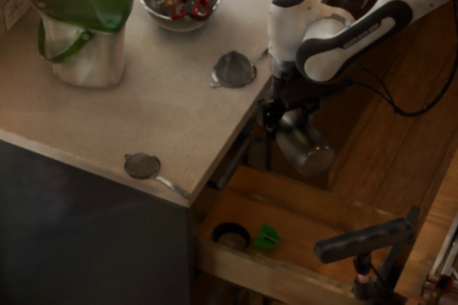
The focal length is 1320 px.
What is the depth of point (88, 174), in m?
2.917
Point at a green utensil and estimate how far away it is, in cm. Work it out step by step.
Position in the image: (261, 239)
Edge pixels: (263, 248), (273, 227)
Span in pixels = √((273 − 263)² + (248 − 227)²) = 23 px
Actual span ≈ 5.4 cm
Depth = focal length × actual span / span in pixels = 1320 × 5.4 / 23 = 309.9 cm
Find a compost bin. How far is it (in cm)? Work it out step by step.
Position in the image: (87, 33)
Edge pixels: (34, 9), (125, 23)
Span in pixels = √((125 − 34)² + (23 − 9)²) = 92 px
Actual span ≈ 19.6 cm
Depth = focal length × actual span / span in pixels = 1320 × 19.6 / 92 = 281.2 cm
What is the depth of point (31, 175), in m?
3.013
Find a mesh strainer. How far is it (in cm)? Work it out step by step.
Position in the image: (239, 74)
Edge pixels: (238, 52), (239, 87)
Span in pixels = √((239 − 238)² + (87 − 52)²) = 35 px
Actual span ≈ 8.1 cm
Depth = focal length × actual span / span in pixels = 1320 × 8.1 / 35 = 305.5 cm
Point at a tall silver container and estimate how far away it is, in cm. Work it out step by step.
Position in the image: (303, 137)
Edge pixels: (286, 158), (315, 129)
Span in pixels = √((315 − 286)² + (158 − 129)²) = 41 px
Actual span ≈ 8.6 cm
Depth = focal length × actual span / span in pixels = 1320 × 8.6 / 41 = 276.9 cm
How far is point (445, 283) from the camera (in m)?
2.768
